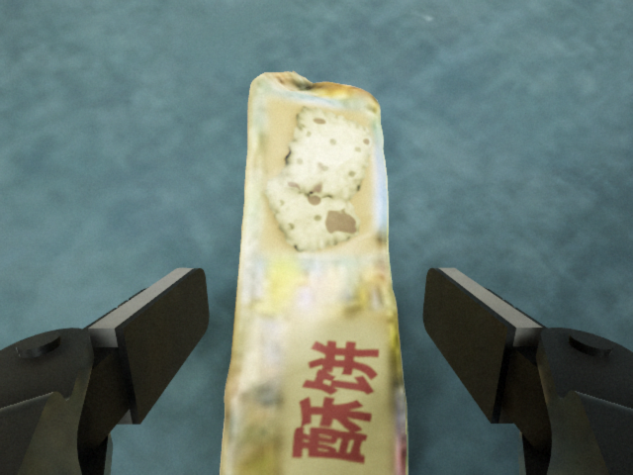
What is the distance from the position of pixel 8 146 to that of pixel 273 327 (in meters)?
0.198

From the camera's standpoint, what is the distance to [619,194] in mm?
147

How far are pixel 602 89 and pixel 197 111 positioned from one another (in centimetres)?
24.5

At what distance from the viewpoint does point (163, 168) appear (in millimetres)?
151

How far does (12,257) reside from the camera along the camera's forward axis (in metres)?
0.138

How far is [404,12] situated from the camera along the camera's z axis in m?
0.183

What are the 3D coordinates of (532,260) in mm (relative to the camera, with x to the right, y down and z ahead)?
(108, 12, 137)

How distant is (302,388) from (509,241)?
0.424 feet

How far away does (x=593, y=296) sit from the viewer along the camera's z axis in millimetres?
132

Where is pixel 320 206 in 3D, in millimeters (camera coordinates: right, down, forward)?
(1, -10, 85)

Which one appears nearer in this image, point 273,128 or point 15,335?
point 273,128

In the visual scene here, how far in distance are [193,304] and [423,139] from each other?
145 mm

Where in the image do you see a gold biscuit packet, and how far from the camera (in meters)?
(311, 312), 0.073 meters

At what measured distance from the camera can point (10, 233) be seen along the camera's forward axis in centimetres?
14.1

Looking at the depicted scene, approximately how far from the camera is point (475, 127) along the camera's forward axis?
0.158m

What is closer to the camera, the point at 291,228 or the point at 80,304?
the point at 291,228

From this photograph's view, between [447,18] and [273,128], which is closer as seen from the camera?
[273,128]

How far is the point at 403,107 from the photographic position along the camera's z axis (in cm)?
16.2
